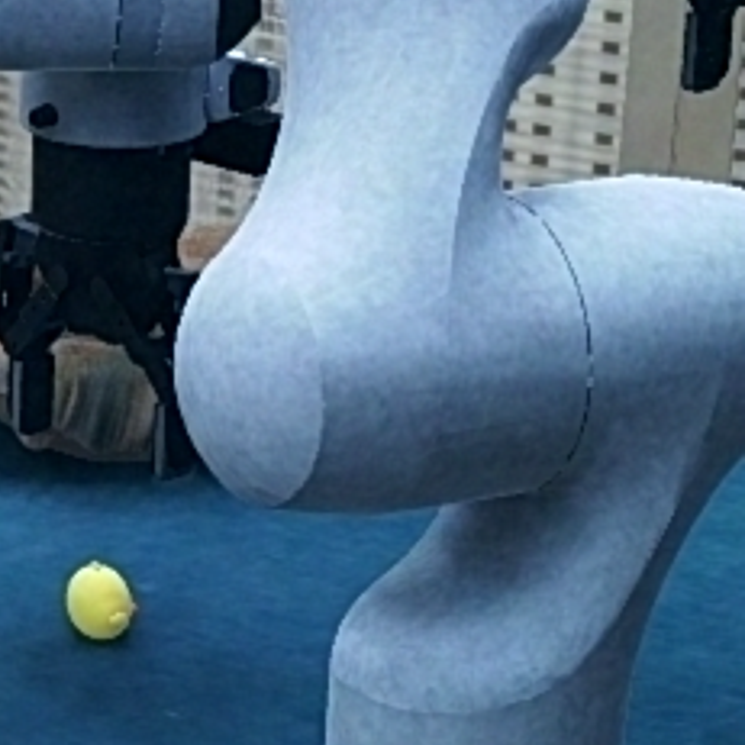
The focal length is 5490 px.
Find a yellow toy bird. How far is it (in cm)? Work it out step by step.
Location: (95, 617)
Edges: (74, 577), (125, 628)
Apparent size = √((125 - 74)² + (628 - 577)²) = 72 px
Actual size ≈ 3.5 cm
Depth = focal length · actual size / apparent size = 5490 · 3.5 / 72 = 266.9 cm
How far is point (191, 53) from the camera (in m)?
2.443
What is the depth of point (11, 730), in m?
2.573
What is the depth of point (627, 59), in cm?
330.7
